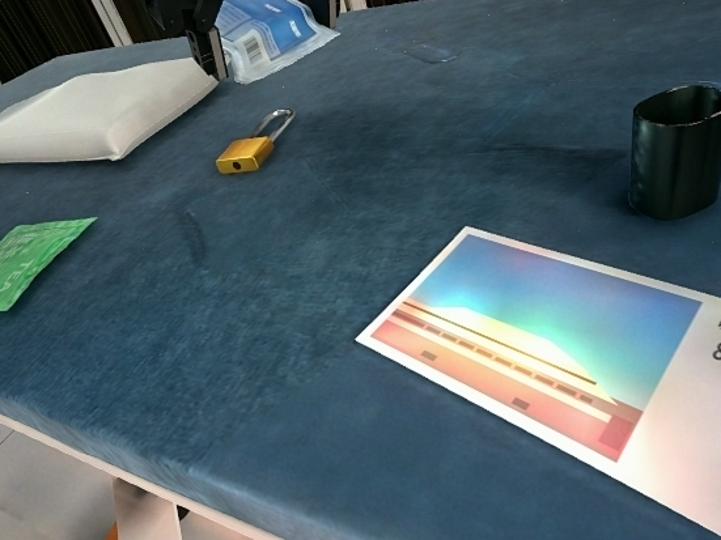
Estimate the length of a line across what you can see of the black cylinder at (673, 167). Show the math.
Real size ≈ 6.2 cm
Edge pixels: (664, 220), (688, 85)
Size in the image = √((688 - 664)² + (220 - 85)²) = 137 px
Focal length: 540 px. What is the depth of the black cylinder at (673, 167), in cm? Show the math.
Distance from the camera = focal length × real size / size in the image = 540 × 6.2 / 137 = 24.4 cm
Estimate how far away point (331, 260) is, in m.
0.296
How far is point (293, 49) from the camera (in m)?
0.355
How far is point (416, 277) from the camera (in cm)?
26.5
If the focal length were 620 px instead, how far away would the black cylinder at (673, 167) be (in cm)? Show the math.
Distance from the camera = focal length × real size / size in the image = 620 × 6.2 / 137 = 28.1 cm
